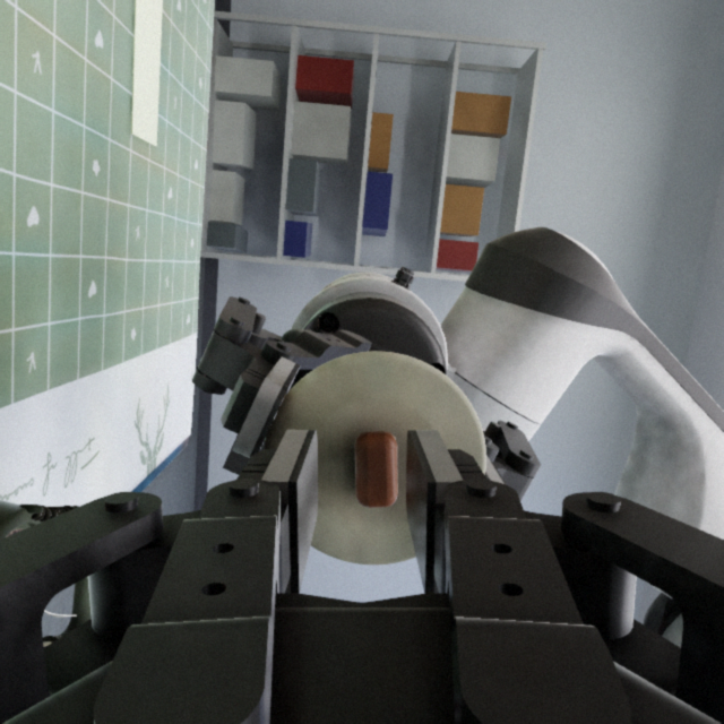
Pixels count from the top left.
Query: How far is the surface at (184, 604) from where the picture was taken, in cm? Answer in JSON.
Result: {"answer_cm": 6.0}
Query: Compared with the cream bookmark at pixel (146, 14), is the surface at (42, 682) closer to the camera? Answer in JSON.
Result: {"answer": true}
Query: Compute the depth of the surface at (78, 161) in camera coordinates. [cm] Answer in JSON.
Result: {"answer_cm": 47.5}
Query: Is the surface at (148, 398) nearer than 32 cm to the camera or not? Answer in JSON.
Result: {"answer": false}
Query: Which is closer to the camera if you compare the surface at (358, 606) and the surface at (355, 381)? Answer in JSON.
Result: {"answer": "surface at (358, 606)"}
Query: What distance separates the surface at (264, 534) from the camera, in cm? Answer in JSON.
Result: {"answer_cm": 7.6}
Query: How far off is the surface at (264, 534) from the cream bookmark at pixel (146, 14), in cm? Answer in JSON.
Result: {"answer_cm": 63.8}
